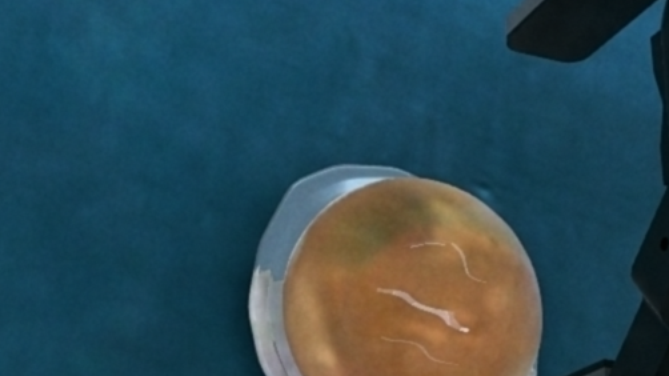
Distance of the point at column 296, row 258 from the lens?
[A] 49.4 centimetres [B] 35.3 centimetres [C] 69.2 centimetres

[B]

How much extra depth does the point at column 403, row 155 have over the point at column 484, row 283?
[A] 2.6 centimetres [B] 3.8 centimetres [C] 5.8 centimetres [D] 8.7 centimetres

[C]

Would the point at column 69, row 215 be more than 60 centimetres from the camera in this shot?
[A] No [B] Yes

[A]

